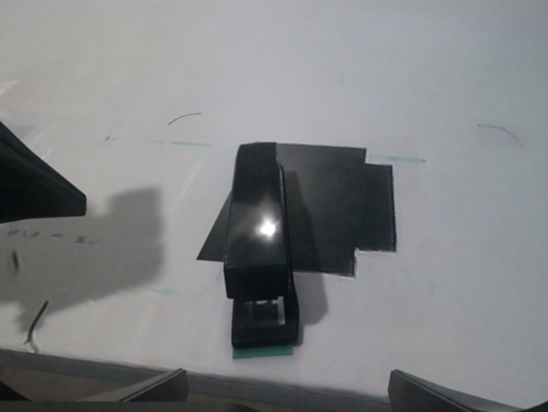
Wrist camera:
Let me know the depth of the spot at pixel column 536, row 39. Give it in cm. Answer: It's roughly 57.5 cm from the lens.
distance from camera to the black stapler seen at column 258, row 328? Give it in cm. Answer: 25.2 cm or so.
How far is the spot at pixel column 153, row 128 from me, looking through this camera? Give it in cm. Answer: 43.6 cm.
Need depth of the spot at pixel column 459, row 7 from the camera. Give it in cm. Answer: It's 67.6 cm away.
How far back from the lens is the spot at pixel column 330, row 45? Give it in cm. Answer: 57.6 cm from the camera.
